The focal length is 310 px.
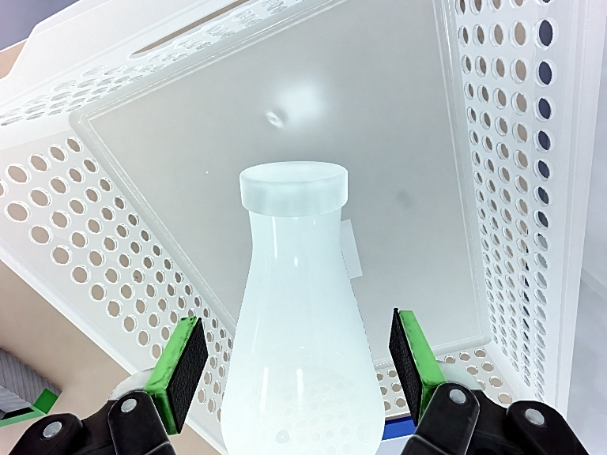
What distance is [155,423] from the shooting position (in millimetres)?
88

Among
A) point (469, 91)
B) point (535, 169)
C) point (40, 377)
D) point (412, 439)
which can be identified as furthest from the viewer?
point (40, 377)

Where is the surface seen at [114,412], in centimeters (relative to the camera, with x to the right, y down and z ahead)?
(-5.5, 5.4, 9.2)

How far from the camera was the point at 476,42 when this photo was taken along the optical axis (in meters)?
0.132

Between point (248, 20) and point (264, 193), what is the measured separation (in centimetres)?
7.1

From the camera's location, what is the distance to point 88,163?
180 mm

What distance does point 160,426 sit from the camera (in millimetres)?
88

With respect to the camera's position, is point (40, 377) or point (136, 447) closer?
point (136, 447)

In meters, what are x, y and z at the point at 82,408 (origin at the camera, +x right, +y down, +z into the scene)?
(-0.221, 0.182, 0.315)

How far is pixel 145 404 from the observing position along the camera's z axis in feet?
0.308

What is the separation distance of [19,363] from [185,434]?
174mm

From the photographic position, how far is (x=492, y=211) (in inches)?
6.76

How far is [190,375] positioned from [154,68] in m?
0.132

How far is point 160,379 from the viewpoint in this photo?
105mm

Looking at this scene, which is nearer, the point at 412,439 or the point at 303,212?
the point at 412,439

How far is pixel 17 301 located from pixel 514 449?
12.27 inches

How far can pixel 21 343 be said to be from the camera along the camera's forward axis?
262 millimetres
